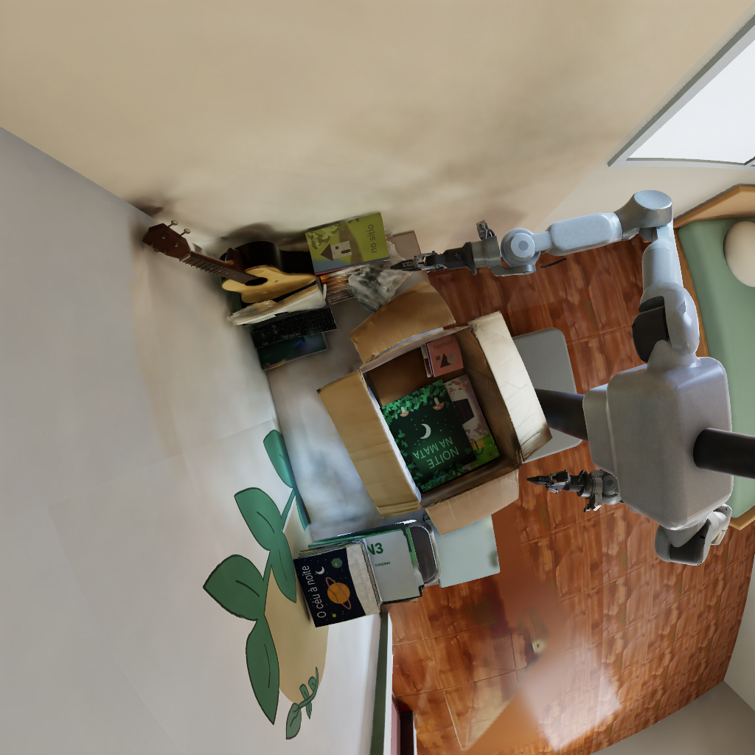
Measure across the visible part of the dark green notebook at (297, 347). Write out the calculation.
True span: about 21.8 cm
Endpoints: (259, 360), (325, 338)
Span in pixels = sqrt((325 - 259)^2 + (360 - 338)^2) = 70 px
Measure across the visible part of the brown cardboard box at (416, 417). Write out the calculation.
True span: about 55.5 cm
Endpoints: (347, 452), (524, 364)
Span in pixels = sqrt((524 - 347)^2 + (452 - 364)^2) = 198 px
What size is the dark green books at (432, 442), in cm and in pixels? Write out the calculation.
True span: about 27.2 cm
Endpoints: (410, 393), (447, 473)
Span in pixels = sqrt((447 - 410)^2 + (473 - 393)^2) = 88 px
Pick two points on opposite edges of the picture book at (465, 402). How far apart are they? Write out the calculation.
True span: about 20.0 cm
Endpoints: (455, 379), (480, 438)
Span in pixels = sqrt((480 - 455)^2 + (438 - 379)^2) = 64 px
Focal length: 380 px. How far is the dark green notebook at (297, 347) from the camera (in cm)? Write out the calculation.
Depth = focal length * true span / span in pixels = 380 * 21.8 / 70 = 118.3 cm
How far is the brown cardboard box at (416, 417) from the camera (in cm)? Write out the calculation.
Depth = focal length * true span / span in pixels = 380 * 55.5 / 198 = 106.5 cm
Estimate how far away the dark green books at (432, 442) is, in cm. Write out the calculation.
Depth = focal length * true span / span in pixels = 380 * 27.2 / 88 = 117.5 cm
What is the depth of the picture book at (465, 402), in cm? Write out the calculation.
Depth = focal length * true span / span in pixels = 380 * 20.0 / 64 = 118.8 cm
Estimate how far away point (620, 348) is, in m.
1.823
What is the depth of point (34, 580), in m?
0.236
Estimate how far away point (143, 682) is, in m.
0.312
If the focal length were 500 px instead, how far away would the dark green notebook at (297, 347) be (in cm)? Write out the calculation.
Depth = focal length * true span / span in pixels = 500 * 21.8 / 70 = 155.7 cm
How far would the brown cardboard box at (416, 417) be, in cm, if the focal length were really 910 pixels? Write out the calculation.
Depth = focal length * true span / span in pixels = 910 * 55.5 / 198 = 255.1 cm
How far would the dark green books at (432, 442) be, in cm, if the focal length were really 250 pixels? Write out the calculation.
Depth = focal length * true span / span in pixels = 250 * 27.2 / 88 = 77.3 cm
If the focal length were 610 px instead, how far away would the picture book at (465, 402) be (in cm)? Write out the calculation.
Depth = focal length * true span / span in pixels = 610 * 20.0 / 64 = 190.6 cm
